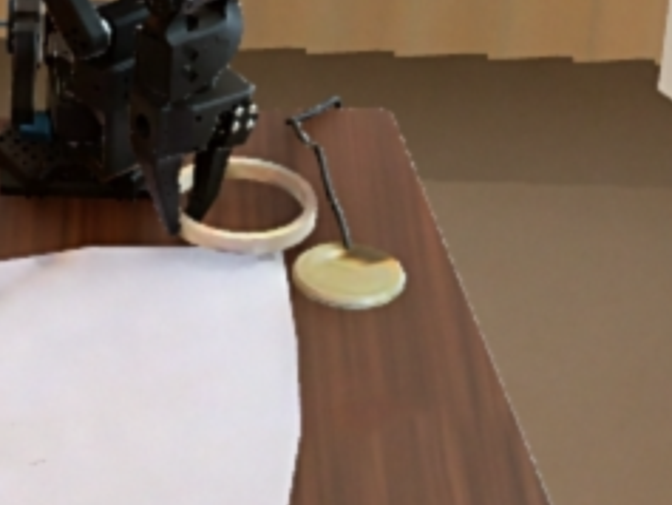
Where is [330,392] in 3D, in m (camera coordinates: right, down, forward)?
(-0.003, 0.078, 1.646)

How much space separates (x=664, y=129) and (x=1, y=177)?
1803mm

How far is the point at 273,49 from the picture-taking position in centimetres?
361.7

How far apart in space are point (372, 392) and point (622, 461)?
51.42 inches

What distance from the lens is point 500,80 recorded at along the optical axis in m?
3.586

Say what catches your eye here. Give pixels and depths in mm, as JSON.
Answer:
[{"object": "cream ring", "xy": [276, 239], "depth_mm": 1751}, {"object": "pale yellow disc", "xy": [358, 273], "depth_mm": 1743}, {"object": "white paper sheet", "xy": [117, 409], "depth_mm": 1613}]

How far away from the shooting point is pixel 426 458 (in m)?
1.599

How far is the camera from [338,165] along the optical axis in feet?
6.112

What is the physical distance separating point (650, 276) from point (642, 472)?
0.368 m

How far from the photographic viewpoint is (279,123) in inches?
75.00

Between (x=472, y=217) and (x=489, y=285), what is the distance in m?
0.142

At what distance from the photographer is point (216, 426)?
160.6 centimetres

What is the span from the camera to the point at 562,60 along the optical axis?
11.947 ft

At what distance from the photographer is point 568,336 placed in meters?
3.109

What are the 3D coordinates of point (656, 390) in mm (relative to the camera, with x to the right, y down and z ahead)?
(325, 139, 3034)
